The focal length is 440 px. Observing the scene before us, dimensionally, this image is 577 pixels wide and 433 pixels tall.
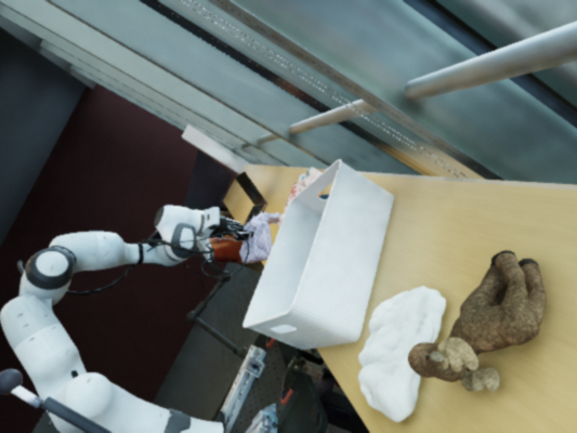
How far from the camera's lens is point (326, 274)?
87.2 cm

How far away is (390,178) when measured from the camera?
3.606 ft

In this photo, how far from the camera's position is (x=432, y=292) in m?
0.69

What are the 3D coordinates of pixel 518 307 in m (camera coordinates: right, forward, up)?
(0.261, 0.494, -0.104)

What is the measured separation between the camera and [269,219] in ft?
5.39

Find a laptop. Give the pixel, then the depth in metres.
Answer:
[247,186], 2.502 metres

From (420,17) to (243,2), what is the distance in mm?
309

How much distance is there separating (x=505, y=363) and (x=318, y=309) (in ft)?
1.22

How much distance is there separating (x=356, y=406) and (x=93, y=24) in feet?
5.01

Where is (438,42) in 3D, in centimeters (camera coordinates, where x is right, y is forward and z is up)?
(26.7, 77.3, 30.8)

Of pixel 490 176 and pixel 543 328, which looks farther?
pixel 490 176

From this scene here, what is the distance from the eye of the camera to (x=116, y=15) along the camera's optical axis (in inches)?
62.10

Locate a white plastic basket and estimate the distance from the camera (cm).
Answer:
(333, 254), 89.5 cm

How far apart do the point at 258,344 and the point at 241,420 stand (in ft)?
0.84

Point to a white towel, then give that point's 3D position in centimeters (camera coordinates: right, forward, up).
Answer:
[394,337], at (17.1, 70.3, -19.4)

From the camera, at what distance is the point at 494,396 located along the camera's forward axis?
1.718ft

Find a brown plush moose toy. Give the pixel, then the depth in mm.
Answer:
[500,306], 513 mm

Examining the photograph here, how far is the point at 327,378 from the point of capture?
963 millimetres

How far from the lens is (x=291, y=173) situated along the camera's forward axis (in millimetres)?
2195

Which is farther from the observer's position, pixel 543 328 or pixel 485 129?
pixel 485 129

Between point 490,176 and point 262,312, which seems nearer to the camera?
point 490,176
